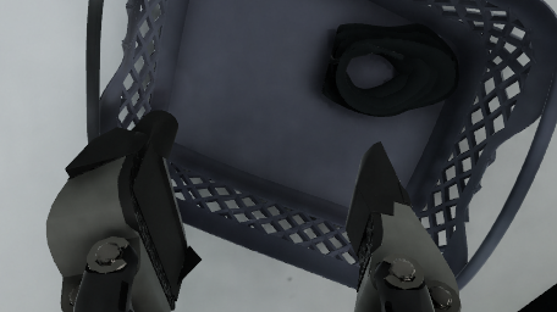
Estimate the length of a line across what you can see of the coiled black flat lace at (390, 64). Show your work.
Physical span ≈ 4.8 cm
Opposite edges: (390, 26), (390, 116)
Span in pixels = 116 − 26 = 90 px
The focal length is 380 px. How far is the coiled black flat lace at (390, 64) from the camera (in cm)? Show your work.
Distance from the camera = focal length × physical span ÷ span in pixels = 380 × 4.8 ÷ 90 = 20.3 cm
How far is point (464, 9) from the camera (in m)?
0.176
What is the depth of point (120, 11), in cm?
22.2
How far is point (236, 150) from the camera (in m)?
0.243
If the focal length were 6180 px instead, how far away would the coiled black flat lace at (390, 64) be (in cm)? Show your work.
Distance from the camera = focal length × physical span ÷ span in pixels = 6180 × 4.8 ÷ 90 = 329.6 cm
